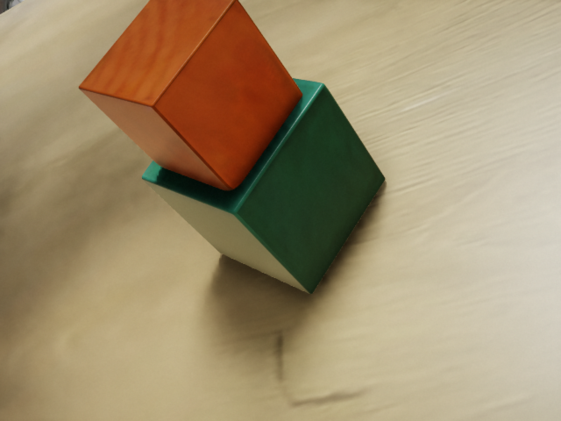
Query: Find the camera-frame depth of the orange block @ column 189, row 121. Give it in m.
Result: 0.177 m
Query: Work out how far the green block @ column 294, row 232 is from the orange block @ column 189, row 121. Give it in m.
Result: 0.053 m
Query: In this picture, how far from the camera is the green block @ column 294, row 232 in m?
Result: 0.211 m
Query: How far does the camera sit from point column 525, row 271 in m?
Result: 0.193 m
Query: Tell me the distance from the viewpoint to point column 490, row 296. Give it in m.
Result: 0.194 m
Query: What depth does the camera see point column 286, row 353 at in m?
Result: 0.218 m
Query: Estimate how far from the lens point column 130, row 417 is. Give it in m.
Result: 0.236 m
